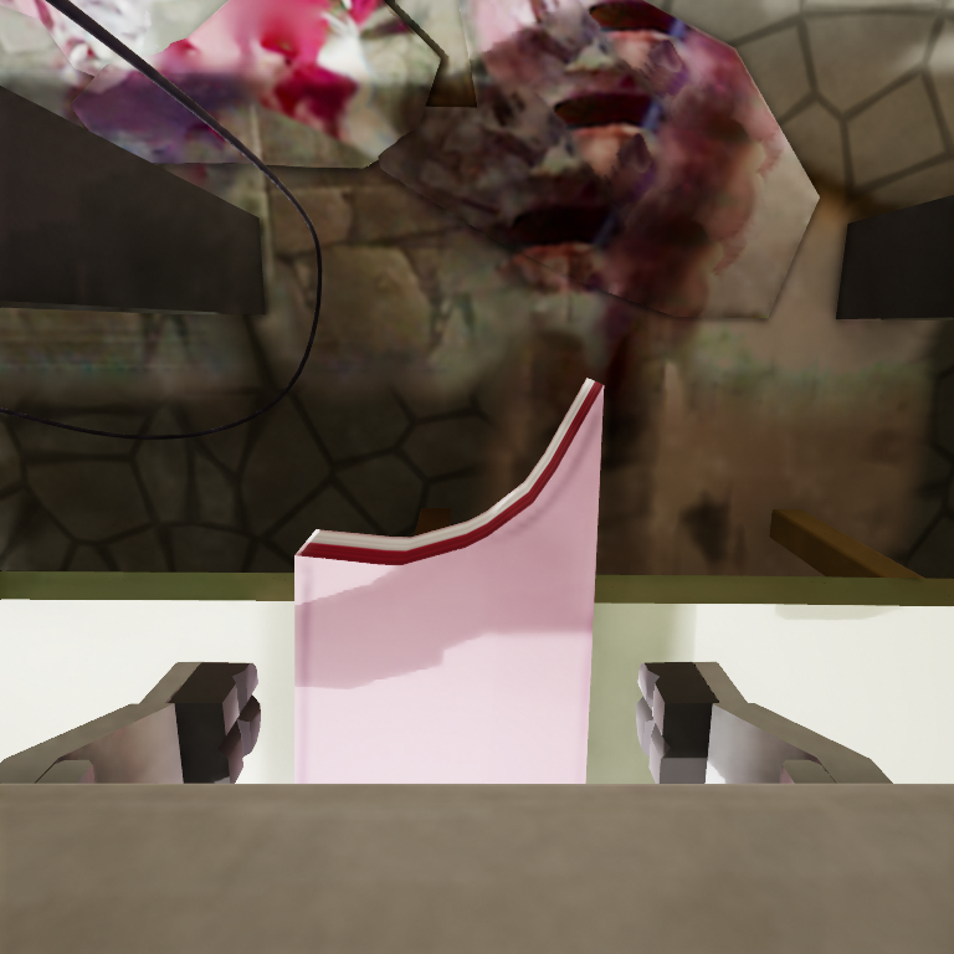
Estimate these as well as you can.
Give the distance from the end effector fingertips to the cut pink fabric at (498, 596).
Approximately 0.021 m
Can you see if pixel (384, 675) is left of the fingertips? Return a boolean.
True
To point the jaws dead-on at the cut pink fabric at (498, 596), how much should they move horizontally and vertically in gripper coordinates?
0.010 m to the right / 0.018 m up
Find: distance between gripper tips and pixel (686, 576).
Approximately 0.073 m
